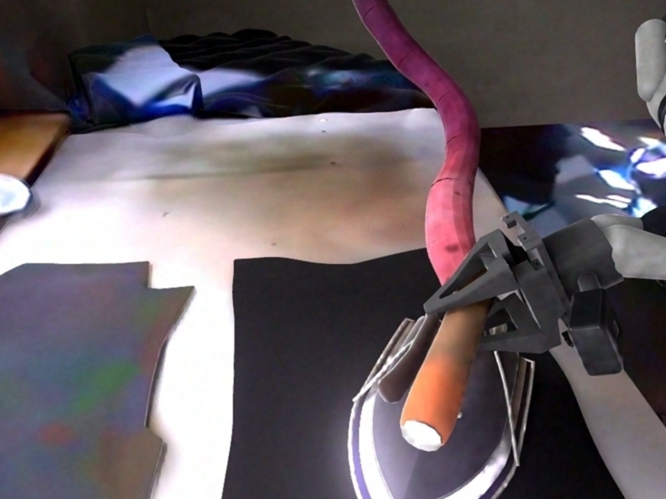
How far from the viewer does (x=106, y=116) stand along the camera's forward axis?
134.9cm

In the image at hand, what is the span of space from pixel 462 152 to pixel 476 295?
0.955ft

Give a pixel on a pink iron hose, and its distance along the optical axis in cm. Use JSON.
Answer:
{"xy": [409, 56], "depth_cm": 78.2}

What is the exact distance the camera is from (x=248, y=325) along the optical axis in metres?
0.694

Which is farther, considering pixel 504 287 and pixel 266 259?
pixel 266 259

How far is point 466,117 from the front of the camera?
2.384 ft

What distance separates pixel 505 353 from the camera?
53.6 centimetres

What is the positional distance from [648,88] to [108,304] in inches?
25.44

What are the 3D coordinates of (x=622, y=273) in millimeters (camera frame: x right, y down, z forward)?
(217, 18, 434)

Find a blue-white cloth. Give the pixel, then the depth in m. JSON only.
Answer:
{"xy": [147, 105], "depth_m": 1.308}

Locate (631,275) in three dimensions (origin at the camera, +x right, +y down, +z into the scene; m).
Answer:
(0.223, 0.019, 0.434)

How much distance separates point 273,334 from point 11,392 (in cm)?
26.1

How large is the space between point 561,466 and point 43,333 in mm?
546

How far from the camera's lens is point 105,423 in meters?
0.576

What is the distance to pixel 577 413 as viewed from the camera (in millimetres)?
565

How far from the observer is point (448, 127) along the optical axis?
0.734 meters

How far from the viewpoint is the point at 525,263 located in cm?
43.9

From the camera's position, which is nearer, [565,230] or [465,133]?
[565,230]

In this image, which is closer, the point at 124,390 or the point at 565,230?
the point at 565,230
